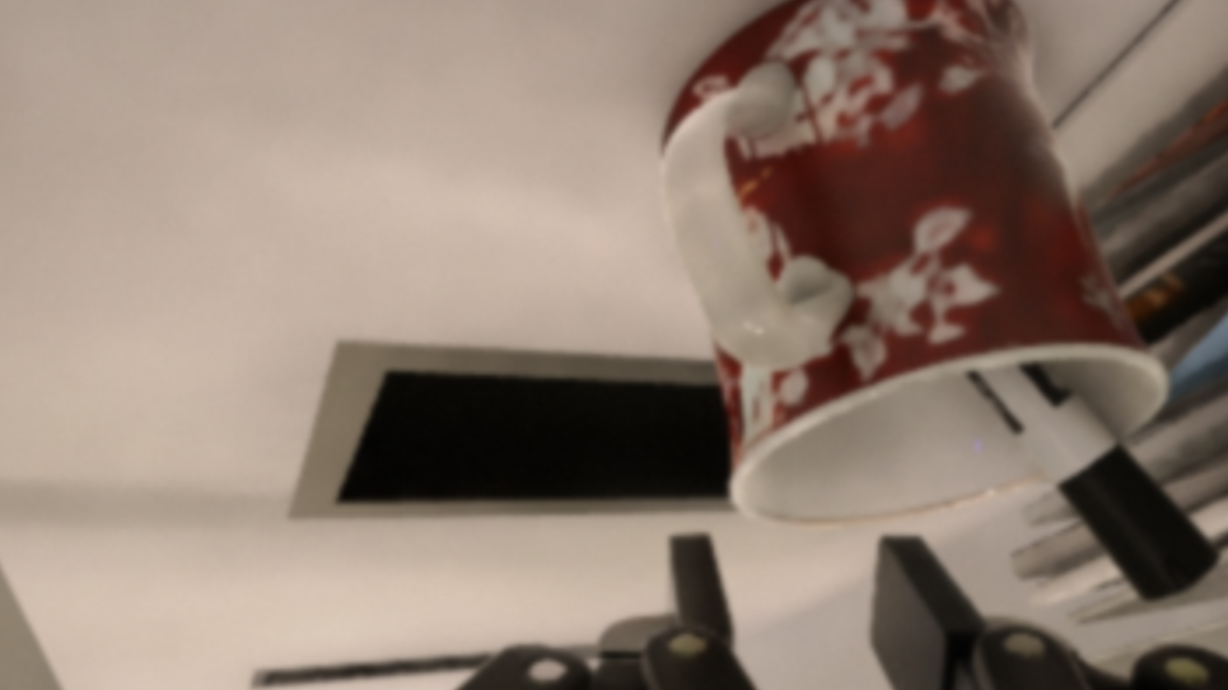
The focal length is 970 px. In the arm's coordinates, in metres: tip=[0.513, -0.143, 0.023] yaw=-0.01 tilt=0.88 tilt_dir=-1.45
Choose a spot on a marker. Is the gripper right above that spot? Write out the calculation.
Marker: at (1047, 439)
Spot straight below the gripper: (671, 60)
Offset right in the image ≈ 0.071 m
Offset up in the image ≈ -0.028 m
Image right, in the arm's axes = (cos(yaw), sin(yaw)) = (cos(-0.01), sin(-0.01)) = (1.000, -0.010)
Image up, in the arm's axes = (-sin(yaw), cos(yaw)) = (0.010, 1.000)
Move = offset right * image right + offset up * image up = 0.071 * (1.000, -0.010) + (-0.028) * (0.010, 1.000) = (0.071, -0.029) m
Goal = tip + move = (0.513, -0.143) + (0.071, -0.029) = (0.584, -0.172) m
Distance to move = sqrt(0.071^2 + (-0.029)^2) = 0.077 m
Lined up (within 0.02 m)? 0.077 >= 0.02, so no
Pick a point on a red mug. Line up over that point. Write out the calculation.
Red mug: at (827, 152)
Spot straight below the gripper: (671, 60)
Offset right in the image ≈ 0.025 m
Offset up in the image ≈ 0.012 m, ignoring height (the point only appears below the landing spot because of the viewpoint)
Image right, in the arm's axes = (cos(yaw), sin(yaw)) = (cos(-0.01), sin(-0.01)) = (1.000, -0.010)
Image up, in the arm's axes = (-sin(yaw), cos(yaw)) = (0.010, 1.000)
Move = offset right * image right + offset up * image up = 0.025 * (1.000, -0.010) + 0.012 * (0.010, 1.000) = (0.025, 0.012) m
Goal = tip + move = (0.513, -0.143) + (0.025, 0.012) = (0.538, -0.131) m
Distance to move = sqrt(0.025^2 + 0.012^2) = 0.028 m
Lined up to begin with (within 0.02 m)? 0.028 >= 0.02, so no
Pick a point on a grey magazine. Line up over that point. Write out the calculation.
Grey magazine: at (1156, 225)
Spot straight below the gripper: (671, 60)
Offset right in the image ≈ 0.137 m
Offset up in the image ≈ -0.057 m
Image right, in the arm's axes = (cos(yaw), sin(yaw)) = (cos(-0.01), sin(-0.01)) = (1.000, -0.010)
Image up, in the arm's axes = (-sin(yaw), cos(yaw)) = (0.010, 1.000)
Move = offset right * image right + offset up * image up = 0.137 * (1.000, -0.010) + (-0.057) * (0.010, 1.000) = (0.136, -0.058) m
Goal = tip + move = (0.513, -0.143) + (0.136, -0.058) = (0.649, -0.201) m
Distance to move = sqrt(0.136^2 + (-0.058)^2) = 0.148 m
Lined up to begin with (within 0.02 m)? 0.148 >= 0.02, so no
